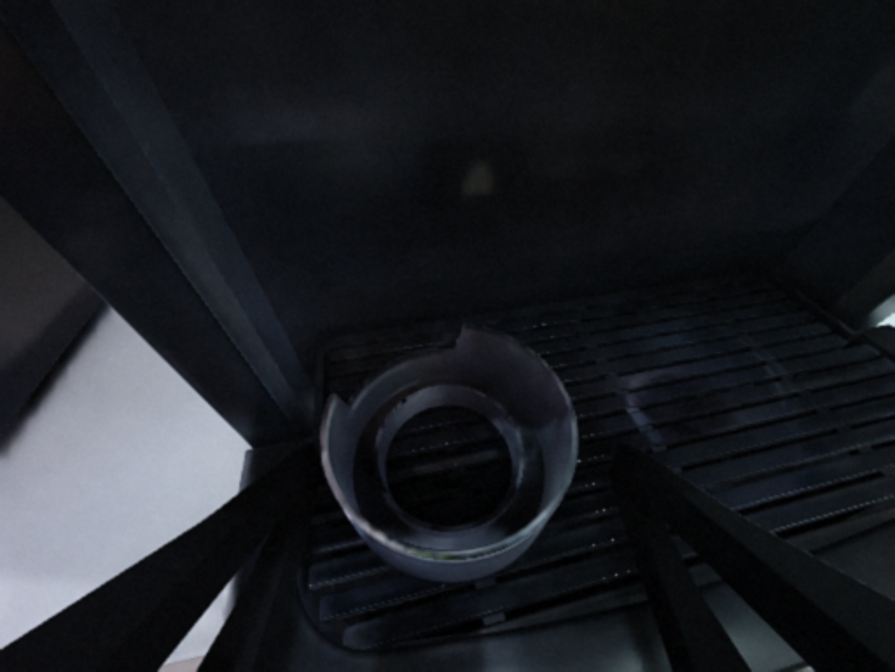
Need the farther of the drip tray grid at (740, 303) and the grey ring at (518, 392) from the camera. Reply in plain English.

The drip tray grid is the farther one.

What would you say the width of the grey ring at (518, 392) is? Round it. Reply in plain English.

Best guess: 7 cm.

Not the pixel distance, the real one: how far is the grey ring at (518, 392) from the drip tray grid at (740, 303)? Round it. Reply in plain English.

Approximately 15 cm.

